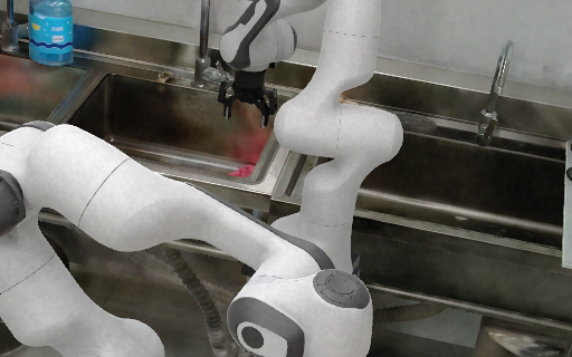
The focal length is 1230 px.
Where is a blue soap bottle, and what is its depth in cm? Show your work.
Position in the image: (56, 35)
Opposite edges: (29, 32), (72, 32)
Size in pixels = 72 - 29 = 43 px
True size ≈ 11.9 cm
Depth = focal length · true size / size in pixels = 1230 · 11.9 / 43 = 340.4 cm
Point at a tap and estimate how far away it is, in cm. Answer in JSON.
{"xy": [484, 142], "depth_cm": 318.8}
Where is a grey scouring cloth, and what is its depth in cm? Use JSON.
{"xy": [407, 118], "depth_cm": 327.4}
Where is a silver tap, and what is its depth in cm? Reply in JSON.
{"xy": [200, 71], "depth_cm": 332.6}
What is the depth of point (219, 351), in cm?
347.8
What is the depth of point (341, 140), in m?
2.399
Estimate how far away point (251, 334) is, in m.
1.496
